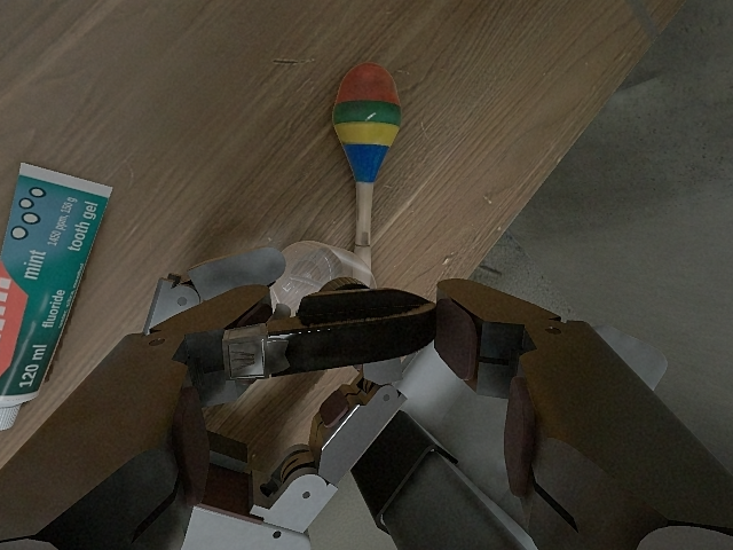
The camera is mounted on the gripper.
- distance from camera to the colourful maraca seen at (x=369, y=109): 279 mm
- the black spray nozzle seen at (x=323, y=327) depth value: 124 mm
- the surface at (x=290, y=103) distance from viewpoint: 313 mm
- point-to-point distance the colourful maraca seen at (x=369, y=109)–the surface at (x=597, y=156): 898 mm
- line length the surface at (x=452, y=210) to the black spray nozzle seen at (x=323, y=327): 294 mm
